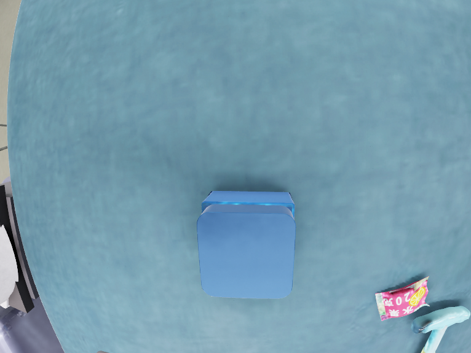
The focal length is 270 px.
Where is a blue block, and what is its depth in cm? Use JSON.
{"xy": [253, 258], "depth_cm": 16.2}
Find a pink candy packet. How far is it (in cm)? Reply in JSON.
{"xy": [401, 307], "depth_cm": 22.3}
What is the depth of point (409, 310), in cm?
22.4
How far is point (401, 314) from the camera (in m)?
0.226
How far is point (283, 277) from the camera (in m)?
0.164
